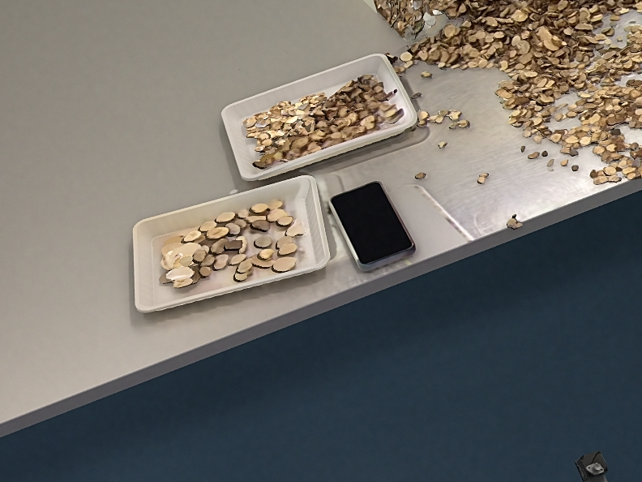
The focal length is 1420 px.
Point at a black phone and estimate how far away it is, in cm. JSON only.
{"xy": [374, 231], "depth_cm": 191.4}
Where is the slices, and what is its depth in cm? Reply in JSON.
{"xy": [360, 102], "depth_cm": 214.1}
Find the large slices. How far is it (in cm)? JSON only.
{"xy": [186, 268], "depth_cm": 196.4}
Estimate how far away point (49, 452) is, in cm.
288.9
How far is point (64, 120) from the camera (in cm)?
236.2
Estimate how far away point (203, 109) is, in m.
2.267
